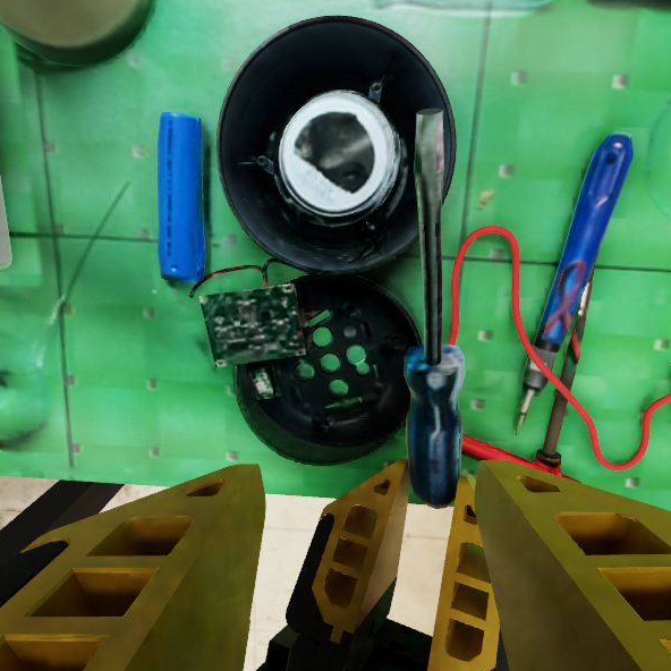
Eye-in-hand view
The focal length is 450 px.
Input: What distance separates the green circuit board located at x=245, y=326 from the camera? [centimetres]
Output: Around 22.2cm
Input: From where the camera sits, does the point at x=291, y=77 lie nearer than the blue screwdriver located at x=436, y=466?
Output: No
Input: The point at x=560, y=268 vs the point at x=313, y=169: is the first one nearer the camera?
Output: No
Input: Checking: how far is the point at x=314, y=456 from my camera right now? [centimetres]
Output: Around 24.8cm
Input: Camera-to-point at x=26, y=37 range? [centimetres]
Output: Around 20.0cm
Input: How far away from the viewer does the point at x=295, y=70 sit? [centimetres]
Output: Around 20.3cm
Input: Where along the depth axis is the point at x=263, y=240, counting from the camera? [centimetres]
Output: Around 19.5cm
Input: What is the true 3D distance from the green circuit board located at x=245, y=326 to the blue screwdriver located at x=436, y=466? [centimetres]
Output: Around 11.4cm
